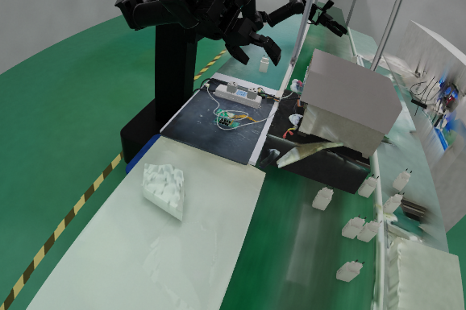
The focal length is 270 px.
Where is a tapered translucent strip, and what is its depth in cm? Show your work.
Location: (285, 161)
Opposite edges: (276, 161), (330, 141)
Span in the image = √((330 - 276)² + (161 - 141)²) = 58 px
Real span ≈ 16.8 cm
Distance from the camera = focal length · real span / span in the image = 270 · 16.8 / 58 = 78.2 cm
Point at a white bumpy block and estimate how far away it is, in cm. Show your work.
Location: (157, 190)
Opposite edges: (141, 187), (185, 194)
Span in the image = √((185 - 141)² + (194 - 187)²) = 45 px
Real span ≈ 10.9 cm
Distance from the camera = focal length · real span / span in the image = 270 · 10.9 / 45 = 65.4 cm
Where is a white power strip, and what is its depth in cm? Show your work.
Location: (242, 98)
Opposite edges: (215, 89), (260, 103)
Span in the image = √((260 - 215)² + (103 - 89)²) = 47 px
Real span ≈ 18.0 cm
Distance from the camera = focal length · real span / span in the image = 270 · 18.0 / 47 = 103.4 cm
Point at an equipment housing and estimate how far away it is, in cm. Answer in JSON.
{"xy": [312, 124], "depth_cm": 75.1}
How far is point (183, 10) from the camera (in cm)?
60.5
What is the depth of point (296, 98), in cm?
80.1
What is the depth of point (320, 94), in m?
0.68
